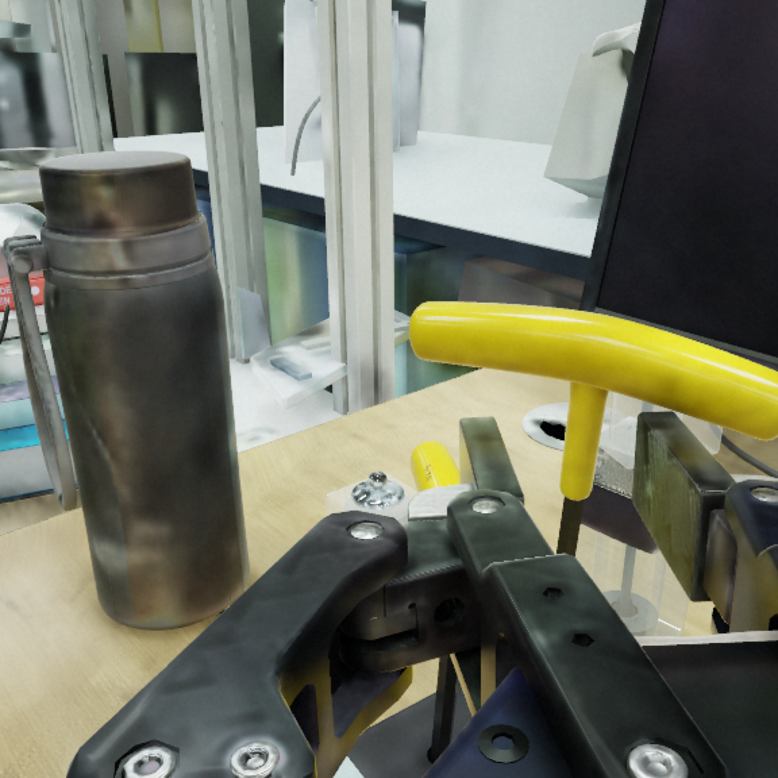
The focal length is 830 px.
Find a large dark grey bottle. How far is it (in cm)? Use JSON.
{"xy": [168, 382], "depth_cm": 38.1}
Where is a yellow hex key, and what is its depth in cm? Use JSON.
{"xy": [631, 362], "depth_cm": 16.8}
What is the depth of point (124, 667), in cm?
40.7
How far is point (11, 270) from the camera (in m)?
0.377
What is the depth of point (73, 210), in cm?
35.2
